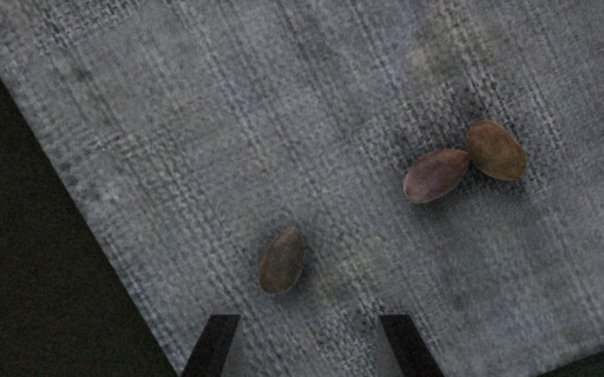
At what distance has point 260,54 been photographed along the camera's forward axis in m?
0.126

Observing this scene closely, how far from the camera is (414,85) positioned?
12.6cm

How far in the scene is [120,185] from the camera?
132 mm

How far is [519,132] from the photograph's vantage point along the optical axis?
4.99 inches

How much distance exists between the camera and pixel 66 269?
0.138 m

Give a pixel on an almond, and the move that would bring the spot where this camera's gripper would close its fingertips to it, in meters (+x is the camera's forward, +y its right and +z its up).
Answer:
(276, 258), offset (0.009, -0.009, 0.022)

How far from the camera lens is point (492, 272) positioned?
133mm

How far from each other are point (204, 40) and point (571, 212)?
0.108 metres

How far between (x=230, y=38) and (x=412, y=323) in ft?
0.276

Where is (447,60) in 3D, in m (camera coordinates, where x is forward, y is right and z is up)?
(0.125, 0.038, 0.033)

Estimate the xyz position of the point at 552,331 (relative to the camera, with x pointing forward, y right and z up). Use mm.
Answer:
(134, 70, -40)

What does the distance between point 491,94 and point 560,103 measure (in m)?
0.018

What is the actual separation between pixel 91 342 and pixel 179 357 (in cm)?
2.7

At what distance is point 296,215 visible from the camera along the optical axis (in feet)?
0.434

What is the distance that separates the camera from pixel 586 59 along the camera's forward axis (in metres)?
0.123
